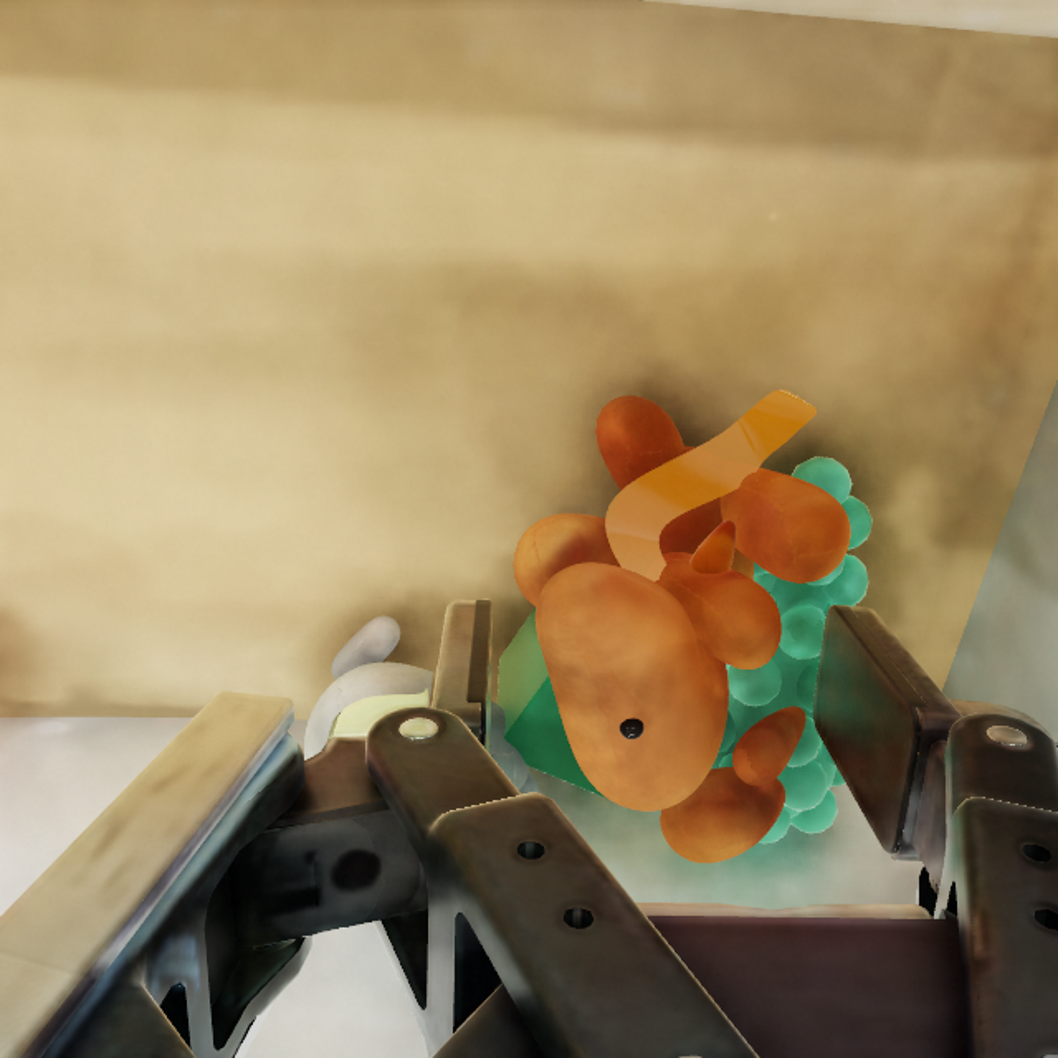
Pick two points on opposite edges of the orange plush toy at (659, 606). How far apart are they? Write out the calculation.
Actual size ~ 4.4 cm
Edge pixels: (514, 571), (781, 636)
Size in pixels = sqrt((781 - 514)**2 + (636 - 571)**2) = 275 px
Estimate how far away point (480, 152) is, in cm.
16.7
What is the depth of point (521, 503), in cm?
20.6
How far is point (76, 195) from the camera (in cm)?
16.9
